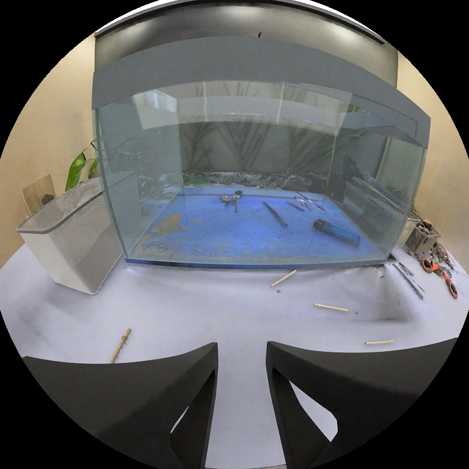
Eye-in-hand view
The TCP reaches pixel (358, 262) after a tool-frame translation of 0.175 m to the right, 0.031 m up and 0.125 m forward.
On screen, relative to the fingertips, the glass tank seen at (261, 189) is higher.
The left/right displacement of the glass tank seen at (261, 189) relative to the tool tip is 0.019 m to the right.
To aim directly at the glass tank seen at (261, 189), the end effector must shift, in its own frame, up.
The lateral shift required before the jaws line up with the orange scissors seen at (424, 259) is 0.380 m to the right.
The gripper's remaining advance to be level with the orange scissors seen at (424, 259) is 0.115 m.
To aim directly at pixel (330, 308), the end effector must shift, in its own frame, down.
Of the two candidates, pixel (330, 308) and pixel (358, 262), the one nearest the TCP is pixel (330, 308).
